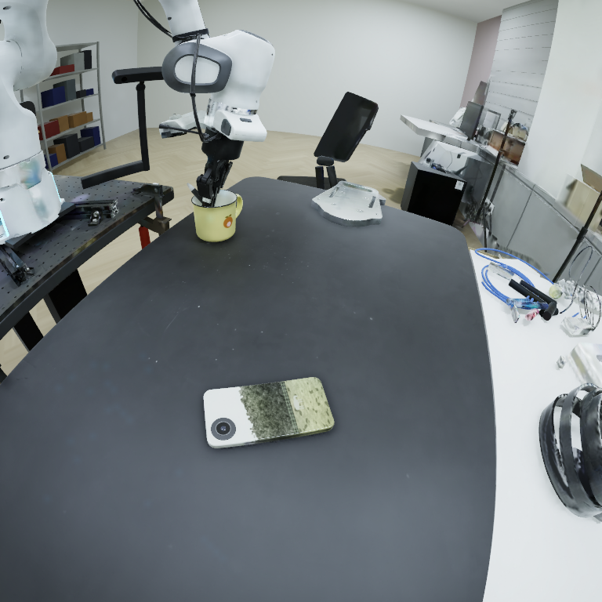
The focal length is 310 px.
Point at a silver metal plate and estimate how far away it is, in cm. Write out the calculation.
Position in the image: (328, 205)
Edge pixels: (316, 196), (381, 212)
Size in pixels = √((381 - 316)² + (212 - 196)²) = 67 px
Actual size ≈ 18.0 cm
Depth = focal length · actual size / size in pixels = 310 · 18.0 / 67 = 83.3 cm
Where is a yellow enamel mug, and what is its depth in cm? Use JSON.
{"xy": [217, 219], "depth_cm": 58.1}
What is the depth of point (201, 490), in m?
0.274
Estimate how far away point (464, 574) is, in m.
0.209
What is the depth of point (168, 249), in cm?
59.0
